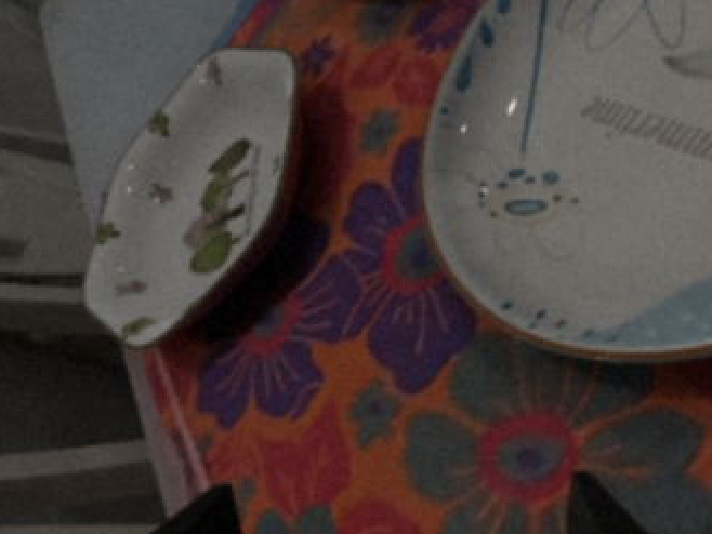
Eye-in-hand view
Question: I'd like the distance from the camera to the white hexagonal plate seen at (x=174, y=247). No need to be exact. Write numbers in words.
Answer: Forty-five centimetres.

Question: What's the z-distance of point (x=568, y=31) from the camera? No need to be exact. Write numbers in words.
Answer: Twenty-eight centimetres.

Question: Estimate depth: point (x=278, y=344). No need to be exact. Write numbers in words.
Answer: Thirty-four centimetres.

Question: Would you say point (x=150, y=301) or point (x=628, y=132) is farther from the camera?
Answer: Point (x=150, y=301).

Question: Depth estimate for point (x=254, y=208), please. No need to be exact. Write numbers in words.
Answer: Forty centimetres.

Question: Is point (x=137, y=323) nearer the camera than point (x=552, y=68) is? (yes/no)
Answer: No.

